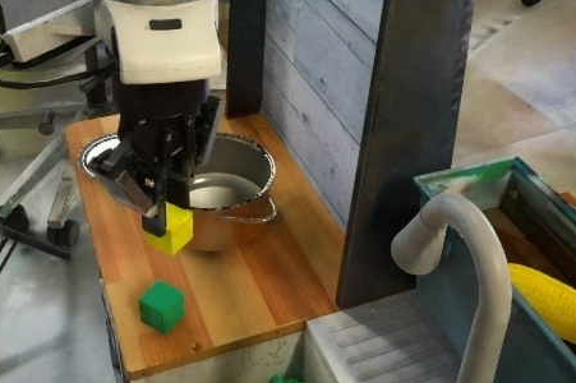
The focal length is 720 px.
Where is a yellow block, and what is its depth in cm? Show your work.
Location: (178, 227)
Edges: (161, 250), (181, 209)
Size in pixels = sqrt((181 - 161)^2 + (250 - 209)^2) = 46 px
Real size: about 3.8 cm
Distance = focal length * real size / size in pixels = 720 * 3.8 / 46 = 59.5 cm
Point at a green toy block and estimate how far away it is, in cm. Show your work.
Location: (162, 309)
Edges: (144, 324), (178, 289)
Size in pixels = sqrt((178 - 144)^2 + (324 - 289)^2) = 49 px
Real size: about 4.4 cm
Distance = focal length * real size / size in pixels = 720 * 4.4 / 49 = 64.7 cm
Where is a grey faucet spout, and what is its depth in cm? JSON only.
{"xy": [483, 354], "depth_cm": 46.2}
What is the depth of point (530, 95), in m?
2.121
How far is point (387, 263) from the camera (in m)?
0.661
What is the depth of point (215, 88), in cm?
187.5
